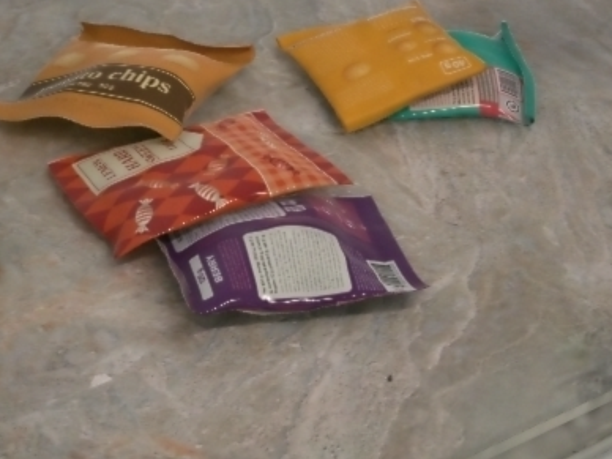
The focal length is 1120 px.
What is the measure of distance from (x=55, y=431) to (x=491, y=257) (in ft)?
1.00

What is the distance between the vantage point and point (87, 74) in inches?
32.66

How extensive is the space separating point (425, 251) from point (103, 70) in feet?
0.92

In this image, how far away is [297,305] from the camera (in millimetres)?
661

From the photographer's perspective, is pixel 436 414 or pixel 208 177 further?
pixel 208 177

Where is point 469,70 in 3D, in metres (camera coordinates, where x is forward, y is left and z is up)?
(0.869, -0.128, 0.125)

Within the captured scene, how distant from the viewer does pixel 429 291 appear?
0.71 m

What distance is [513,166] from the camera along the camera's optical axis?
83.7 centimetres

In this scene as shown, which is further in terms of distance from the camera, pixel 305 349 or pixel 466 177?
pixel 466 177

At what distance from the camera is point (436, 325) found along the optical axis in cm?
68.1

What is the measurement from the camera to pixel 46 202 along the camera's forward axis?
2.492 feet

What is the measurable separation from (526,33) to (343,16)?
0.17 m

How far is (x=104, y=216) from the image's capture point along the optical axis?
28.56 inches

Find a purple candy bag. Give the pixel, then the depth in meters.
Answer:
(237, 262), 0.667 meters

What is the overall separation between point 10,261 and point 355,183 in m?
0.24

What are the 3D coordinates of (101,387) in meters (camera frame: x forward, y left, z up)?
(0.622, 0.111, -0.086)

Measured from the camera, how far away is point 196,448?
23.20 inches

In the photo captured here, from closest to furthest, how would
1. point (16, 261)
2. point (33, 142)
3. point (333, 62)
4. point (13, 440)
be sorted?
point (13, 440), point (16, 261), point (33, 142), point (333, 62)

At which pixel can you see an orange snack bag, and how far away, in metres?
(97, 59), 0.862 metres
